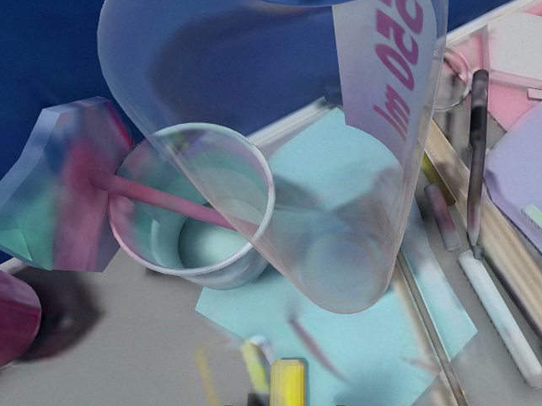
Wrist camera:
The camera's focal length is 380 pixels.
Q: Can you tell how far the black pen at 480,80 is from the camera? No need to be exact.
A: around 27 cm
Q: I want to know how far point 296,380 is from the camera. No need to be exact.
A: around 20 cm
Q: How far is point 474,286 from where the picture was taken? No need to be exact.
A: around 22 cm
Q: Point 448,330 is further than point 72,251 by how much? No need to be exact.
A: around 6 cm
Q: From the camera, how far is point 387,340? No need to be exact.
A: around 22 cm
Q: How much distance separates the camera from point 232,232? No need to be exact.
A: around 24 cm
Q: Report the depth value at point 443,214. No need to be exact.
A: around 23 cm
